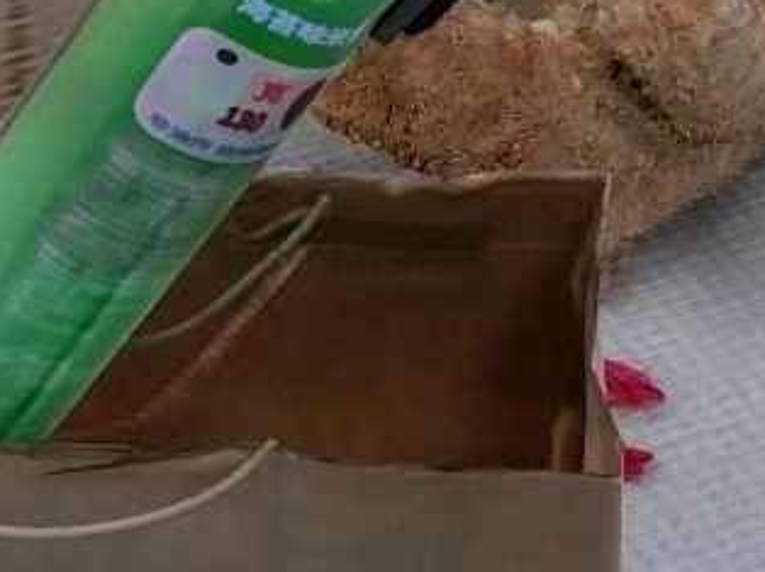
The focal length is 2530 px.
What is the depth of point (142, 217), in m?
0.649
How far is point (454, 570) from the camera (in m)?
0.716
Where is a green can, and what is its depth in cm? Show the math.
Pixel: (157, 178)
Endpoints: (59, 39), (245, 187)
Span in the image = sqrt((245 - 59)^2 + (187 - 39)^2) = 238 px
Actual span ≈ 6.2 cm
Distance = focal length * actual span / span in the image = 2530 * 6.2 / 238 = 65.9 cm
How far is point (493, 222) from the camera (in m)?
0.802
